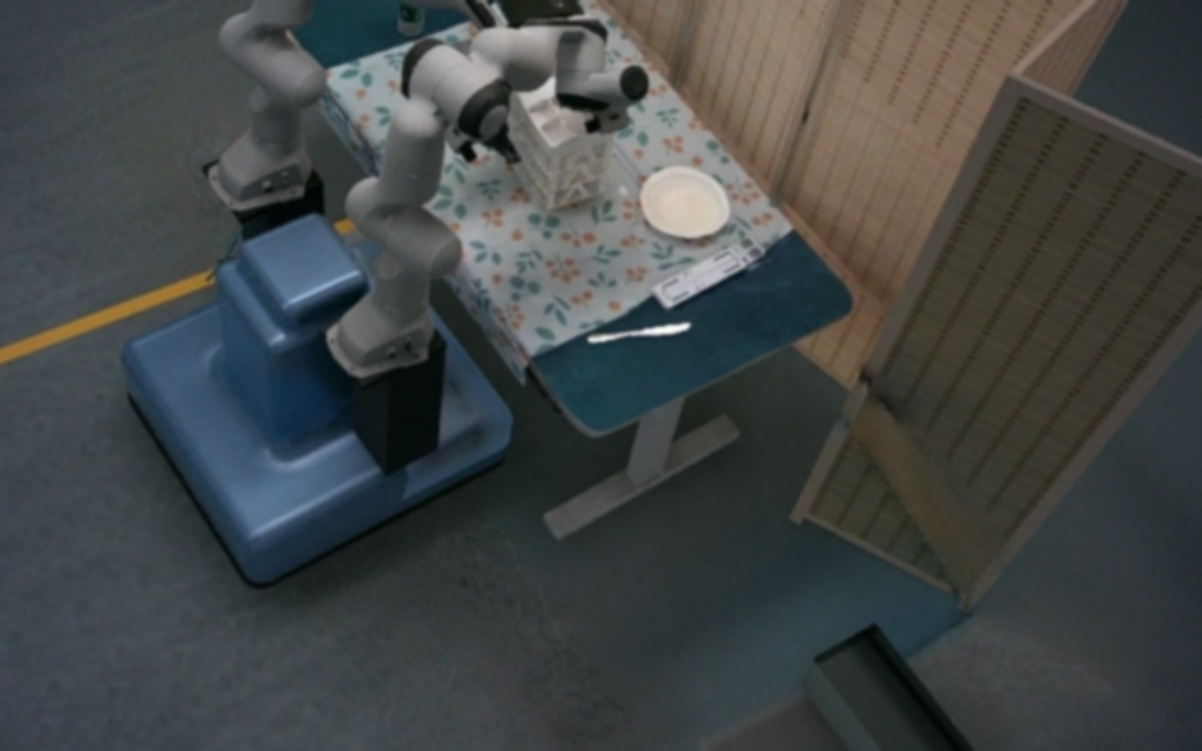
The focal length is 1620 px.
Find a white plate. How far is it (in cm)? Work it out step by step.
Location: (682, 203)
Endpoints: (640, 202), (728, 202)
Apparent size = 728 - 640 = 88 px
Actual size ≈ 20.1 cm
Depth = focal length · actual size / apparent size = 1620 · 20.1 / 88 = 370.0 cm
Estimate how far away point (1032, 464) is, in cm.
340.0
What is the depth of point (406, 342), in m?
3.266
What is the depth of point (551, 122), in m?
3.455
